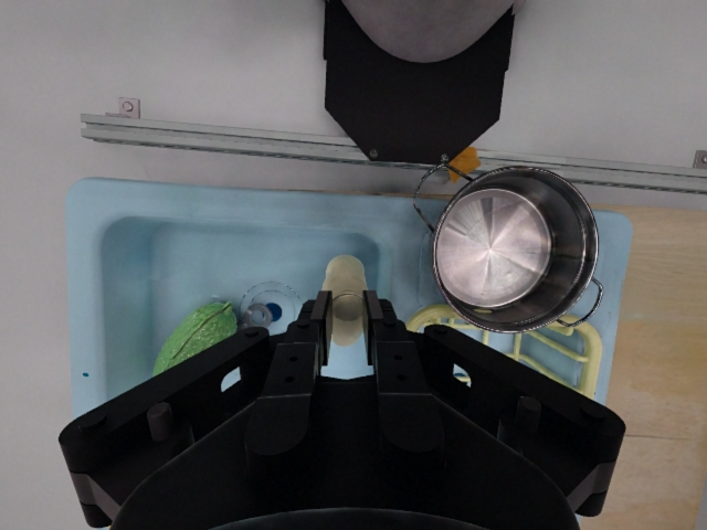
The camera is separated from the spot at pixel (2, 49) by 27 cm.
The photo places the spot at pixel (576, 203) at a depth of 17 cm.
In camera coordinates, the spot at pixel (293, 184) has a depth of 29 cm.
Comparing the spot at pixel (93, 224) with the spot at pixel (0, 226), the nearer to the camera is the spot at pixel (93, 224).
